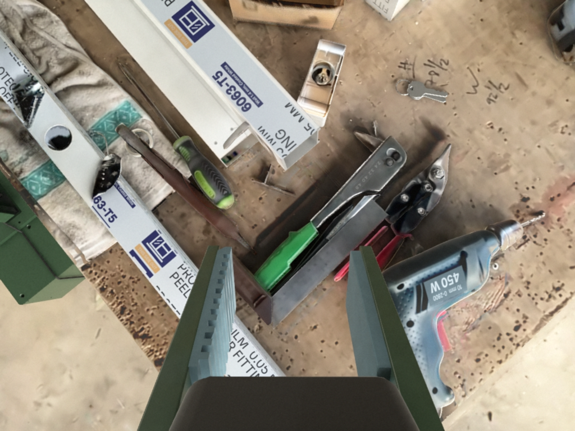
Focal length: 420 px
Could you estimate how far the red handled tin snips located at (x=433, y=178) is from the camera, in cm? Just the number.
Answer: 54.4
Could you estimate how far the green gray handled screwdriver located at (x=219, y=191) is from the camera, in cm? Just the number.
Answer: 53.4
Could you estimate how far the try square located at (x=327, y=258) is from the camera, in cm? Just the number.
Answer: 53.1
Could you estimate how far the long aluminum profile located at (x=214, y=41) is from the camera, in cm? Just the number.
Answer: 45.1
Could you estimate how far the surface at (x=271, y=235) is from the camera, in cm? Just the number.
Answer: 56.2
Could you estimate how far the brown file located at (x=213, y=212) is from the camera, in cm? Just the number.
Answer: 55.7
